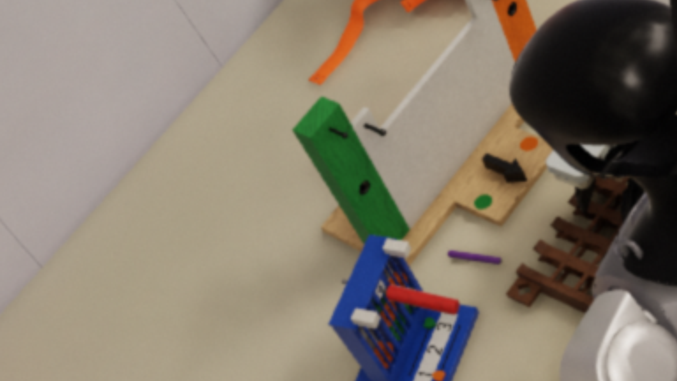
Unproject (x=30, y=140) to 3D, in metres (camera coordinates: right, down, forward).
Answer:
(-0.408, -0.067, 1.543)

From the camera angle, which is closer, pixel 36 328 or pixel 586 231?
pixel 586 231

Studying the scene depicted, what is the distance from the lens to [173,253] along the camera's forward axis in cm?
153.7

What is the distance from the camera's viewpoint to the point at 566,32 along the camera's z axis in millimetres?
808

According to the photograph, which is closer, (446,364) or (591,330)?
(591,330)

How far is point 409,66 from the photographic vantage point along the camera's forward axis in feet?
5.194

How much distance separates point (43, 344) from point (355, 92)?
0.536 metres

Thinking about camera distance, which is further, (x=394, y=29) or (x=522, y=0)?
(x=394, y=29)

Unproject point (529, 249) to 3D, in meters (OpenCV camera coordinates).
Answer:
(0.217, 0.067, 1.329)

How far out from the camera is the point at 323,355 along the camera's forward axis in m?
1.346

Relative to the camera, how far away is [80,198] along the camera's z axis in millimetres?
1634

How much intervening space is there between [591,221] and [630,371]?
480mm

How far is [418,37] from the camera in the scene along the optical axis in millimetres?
1610

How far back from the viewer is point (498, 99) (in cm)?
143.0

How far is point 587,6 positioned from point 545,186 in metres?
0.578

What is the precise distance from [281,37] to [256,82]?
0.085 meters

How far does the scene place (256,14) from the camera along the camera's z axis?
5.755 feet
